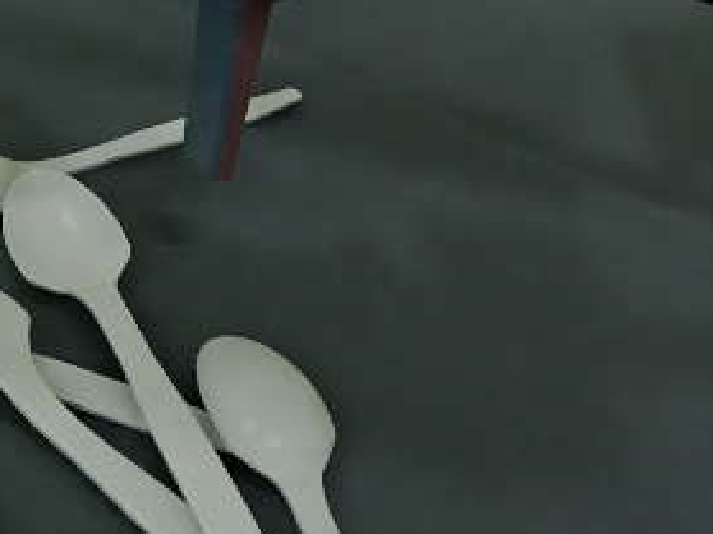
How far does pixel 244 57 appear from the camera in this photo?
0.941ft

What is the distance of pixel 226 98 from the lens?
29.4 cm

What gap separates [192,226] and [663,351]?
0.156 metres

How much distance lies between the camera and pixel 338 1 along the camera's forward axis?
50.1cm

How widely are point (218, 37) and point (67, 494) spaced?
12.3cm

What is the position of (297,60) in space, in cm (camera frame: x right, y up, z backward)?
(-2.5, 8.9, -44.9)

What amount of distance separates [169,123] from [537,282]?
14.4cm

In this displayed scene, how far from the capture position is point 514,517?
0.283 m

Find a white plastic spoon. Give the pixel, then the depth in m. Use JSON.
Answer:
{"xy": [70, 228], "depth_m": 0.332}

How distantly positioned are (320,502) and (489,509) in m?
0.045

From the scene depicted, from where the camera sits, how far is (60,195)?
0.336 meters

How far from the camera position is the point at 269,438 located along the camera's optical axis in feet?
0.896

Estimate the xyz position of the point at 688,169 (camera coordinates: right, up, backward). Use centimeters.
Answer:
(13.5, 4.0, -43.4)

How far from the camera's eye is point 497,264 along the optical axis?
363 millimetres

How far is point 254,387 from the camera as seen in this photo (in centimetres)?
28.2
